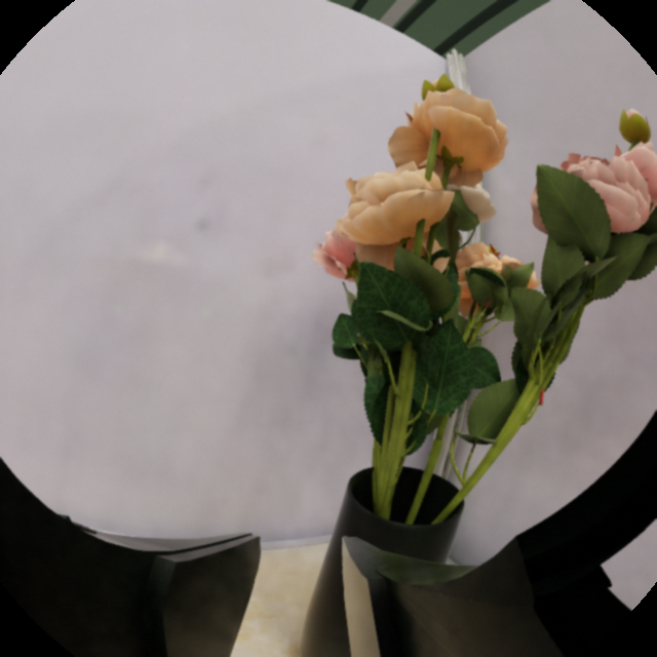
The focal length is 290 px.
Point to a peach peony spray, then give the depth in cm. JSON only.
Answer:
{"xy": [387, 311], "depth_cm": 12.4}

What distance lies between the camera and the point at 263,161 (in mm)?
298

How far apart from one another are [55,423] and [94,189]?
0.28 metres

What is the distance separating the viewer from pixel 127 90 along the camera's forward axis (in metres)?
0.22

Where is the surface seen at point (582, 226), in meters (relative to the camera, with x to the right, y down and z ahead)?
(0.121, -0.049, 0.092)

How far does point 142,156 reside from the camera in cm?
24.1

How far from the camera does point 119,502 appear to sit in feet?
0.81

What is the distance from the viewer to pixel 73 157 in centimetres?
20.3

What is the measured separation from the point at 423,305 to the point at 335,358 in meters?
0.23

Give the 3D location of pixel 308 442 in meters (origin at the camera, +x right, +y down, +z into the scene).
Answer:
(-0.025, 0.143, 0.338)

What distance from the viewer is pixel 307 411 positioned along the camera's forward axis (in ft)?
1.10

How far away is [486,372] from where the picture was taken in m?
0.17

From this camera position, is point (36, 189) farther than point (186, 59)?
No

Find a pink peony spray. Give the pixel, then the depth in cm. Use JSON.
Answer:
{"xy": [569, 197], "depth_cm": 9.0}

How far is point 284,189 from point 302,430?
0.29 meters

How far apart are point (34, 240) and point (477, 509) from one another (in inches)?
27.04

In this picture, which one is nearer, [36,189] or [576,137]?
[36,189]

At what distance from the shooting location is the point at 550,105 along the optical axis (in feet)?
0.79
